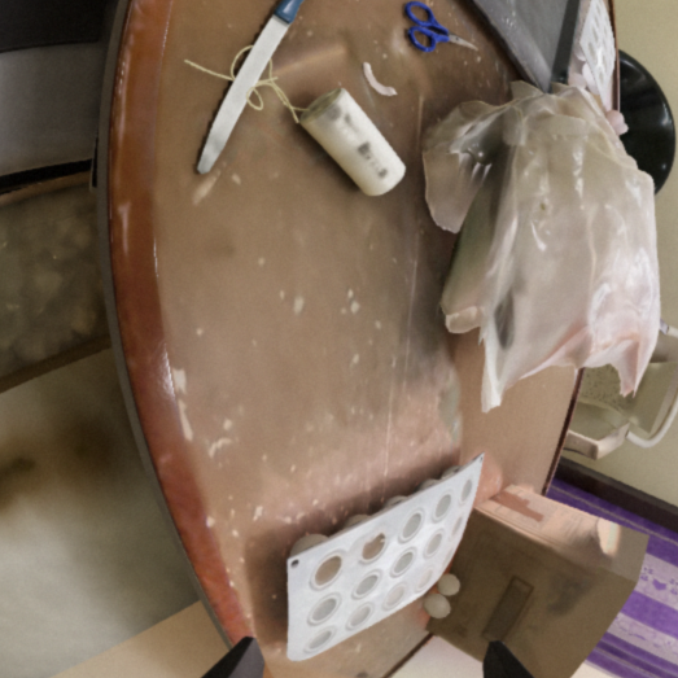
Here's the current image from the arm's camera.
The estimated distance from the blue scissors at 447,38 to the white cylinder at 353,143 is 186 mm.
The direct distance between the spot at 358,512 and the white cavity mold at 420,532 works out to 79 mm.
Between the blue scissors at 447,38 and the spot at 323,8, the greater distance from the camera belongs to the blue scissors at 447,38.
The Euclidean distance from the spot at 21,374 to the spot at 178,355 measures 378 mm.
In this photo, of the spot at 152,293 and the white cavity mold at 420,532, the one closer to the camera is the spot at 152,293.
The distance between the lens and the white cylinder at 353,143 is 210 mm.
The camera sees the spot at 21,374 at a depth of 383 mm.
